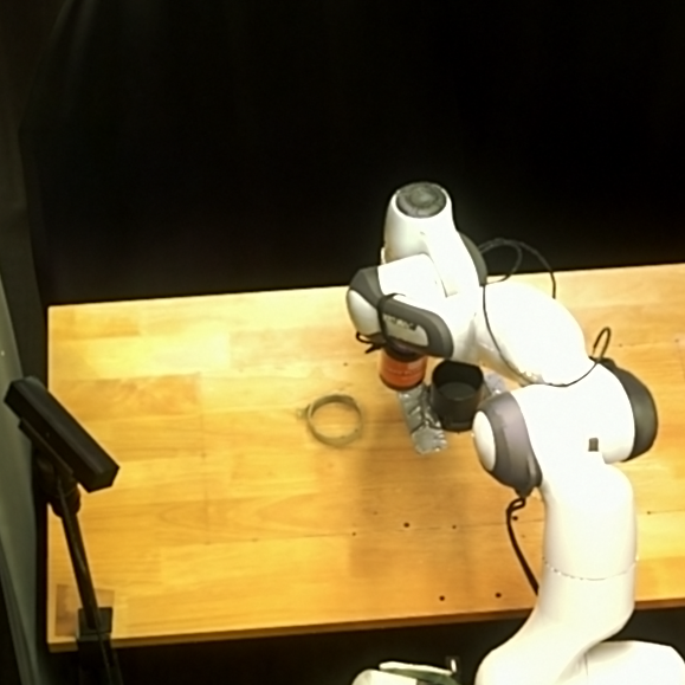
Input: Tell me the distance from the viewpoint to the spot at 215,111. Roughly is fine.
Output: 3.4 m
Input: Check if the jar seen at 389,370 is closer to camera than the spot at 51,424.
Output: Nope
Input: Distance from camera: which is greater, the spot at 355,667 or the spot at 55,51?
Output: The spot at 355,667
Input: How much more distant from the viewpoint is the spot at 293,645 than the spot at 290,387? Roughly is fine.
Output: 0.7 m
